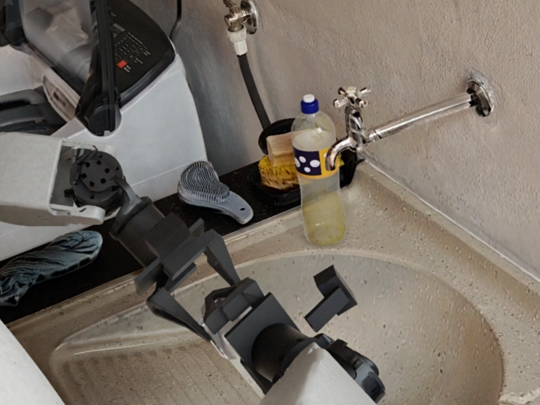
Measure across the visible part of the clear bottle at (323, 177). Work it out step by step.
Real span ≈ 5.5 cm
Endpoints: (299, 181), (338, 176)
Span in pixels = √((338 - 299)² + (181 - 176)²) = 39 px
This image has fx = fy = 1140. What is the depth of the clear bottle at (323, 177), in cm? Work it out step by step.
Distance = focal length · real span / span in pixels = 1140 · 5.5 / 39 = 160.8 cm
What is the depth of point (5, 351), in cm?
65.2
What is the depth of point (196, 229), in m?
1.28
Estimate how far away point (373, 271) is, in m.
1.57
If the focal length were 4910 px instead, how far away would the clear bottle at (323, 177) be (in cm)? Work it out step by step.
Distance = focal length · real span / span in pixels = 4910 · 5.5 / 39 = 692.4 cm
